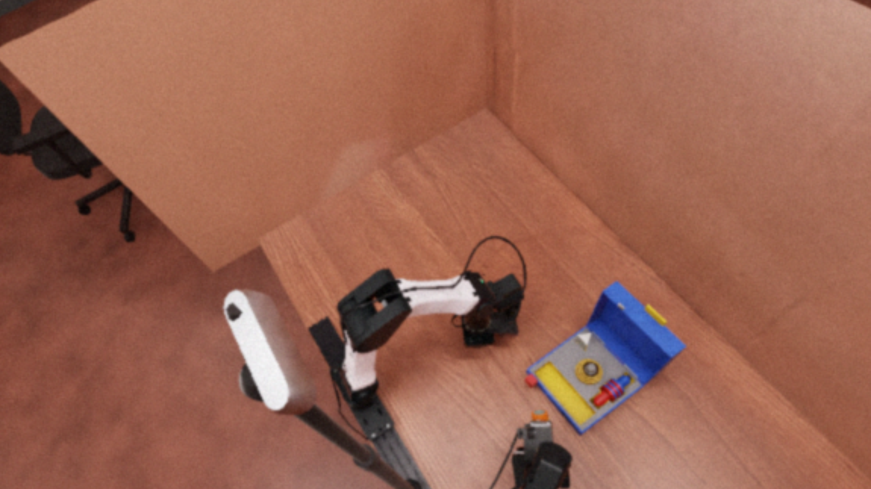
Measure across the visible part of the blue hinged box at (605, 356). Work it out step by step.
Real span ≈ 30.2 cm
Opposite edges: (555, 407), (654, 309)
Span in pixels = √((654 − 555)² + (407 − 309)²) = 139 px
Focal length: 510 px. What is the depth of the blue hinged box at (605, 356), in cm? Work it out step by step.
Depth = focal length × real span / span in pixels = 510 × 30.2 / 139 = 110.8 cm
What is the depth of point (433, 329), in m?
1.287
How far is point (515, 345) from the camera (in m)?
1.235
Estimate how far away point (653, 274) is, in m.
1.265
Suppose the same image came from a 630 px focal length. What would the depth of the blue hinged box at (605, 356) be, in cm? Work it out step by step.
Depth = focal length × real span / span in pixels = 630 × 30.2 / 139 = 136.9 cm
